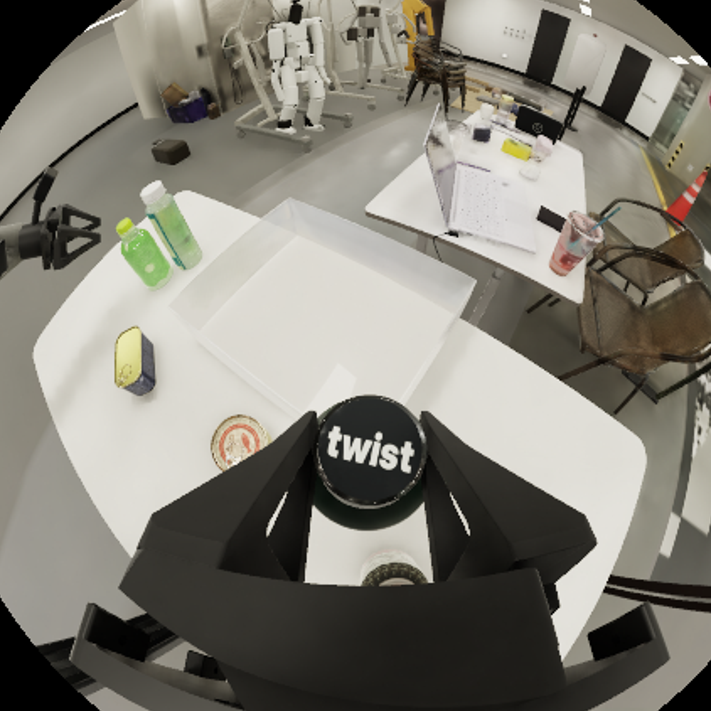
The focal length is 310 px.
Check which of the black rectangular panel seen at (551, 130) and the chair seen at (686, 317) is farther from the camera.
the black rectangular panel
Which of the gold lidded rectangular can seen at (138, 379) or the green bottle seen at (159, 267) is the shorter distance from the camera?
the gold lidded rectangular can
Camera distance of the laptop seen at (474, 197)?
734mm
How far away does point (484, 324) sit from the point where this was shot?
1353mm
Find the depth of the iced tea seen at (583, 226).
496mm
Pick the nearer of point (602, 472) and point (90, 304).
point (602, 472)
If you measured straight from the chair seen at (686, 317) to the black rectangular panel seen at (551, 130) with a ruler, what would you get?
1033mm
